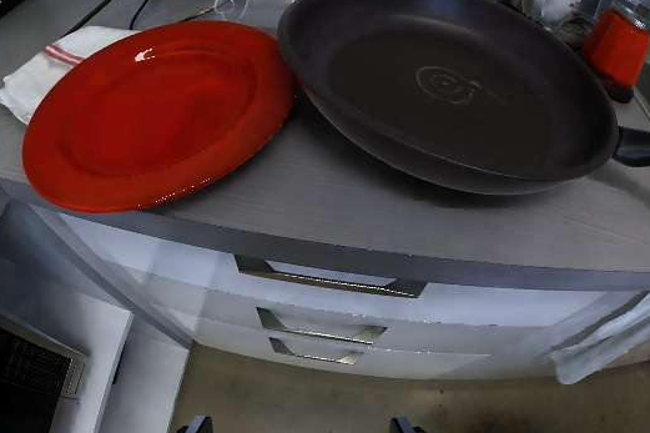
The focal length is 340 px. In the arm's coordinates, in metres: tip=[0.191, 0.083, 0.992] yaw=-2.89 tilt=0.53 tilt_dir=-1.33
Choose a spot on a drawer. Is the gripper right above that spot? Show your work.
Drawer: at (311, 328)
Where the gripper would land: (302, 412)
Gap right in the image ≈ 0.013 m
Gap up in the image ≈ 0.134 m
Image right, in the arm's axes = (cos(yaw), sin(yaw)) = (cos(-2.89), sin(-2.89)) = (-0.969, -0.249)
Image up, in the arm's axes = (-sin(yaw), cos(yaw)) = (0.249, -0.969)
Move = gap right × image right + gap up × image up = 0.013 × (-0.969, -0.249) + 0.134 × (0.249, -0.969) = (0.021, -0.133) m
New position = tip + move = (0.191, 0.083) + (0.021, -0.133) = (0.212, -0.050) m
Distance to move = √(0.021² + (-0.133)²) = 0.135 m
Lined up (within 0.02 m)? 0.135 ≥ 0.02, so no
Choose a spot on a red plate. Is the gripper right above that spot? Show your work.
Red plate: at (122, 104)
Where the gripper would land: (302, 412)
Gap right in the image ≈ -0.170 m
Gap up in the image ≈ 0.241 m
Image right, in the arm's axes = (cos(yaw), sin(yaw)) = (cos(-2.89), sin(-2.89)) = (-0.969, -0.249)
Image up, in the arm's axes = (-sin(yaw), cos(yaw)) = (0.249, -0.969)
Move = gap right × image right + gap up × image up = -0.170 × (-0.969, -0.249) + 0.241 × (0.249, -0.969) = (0.225, -0.191) m
New position = tip + move = (0.191, 0.083) + (0.225, -0.191) = (0.416, -0.108) m
Distance to move = √(0.225² + (-0.191)²) = 0.295 m
Lined up (within 0.02 m)? 0.295 ≥ 0.02, so no
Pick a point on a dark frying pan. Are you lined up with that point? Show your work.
Dark frying pan: at (529, 125)
Where the gripper would land: (302, 412)
Gap right in the image ≈ 0.211 m
Gap up in the image ≈ 0.214 m
Image right, in the arm's axes = (cos(yaw), sin(yaw)) = (cos(-2.89), sin(-2.89)) = (-0.969, -0.249)
Image up, in the arm's axes = (-sin(yaw), cos(yaw)) = (0.249, -0.969)
Move = gap right × image right + gap up × image up = 0.211 × (-0.969, -0.249) + 0.214 × (0.249, -0.969) = (-0.151, -0.260) m
New position = tip + move = (0.191, 0.083) + (-0.151, -0.260) = (0.040, -0.177) m
Distance to move = √((-0.151)² + (-0.260)²) = 0.301 m
Lined up (within 0.02 m)? 0.301 ≥ 0.02, so no
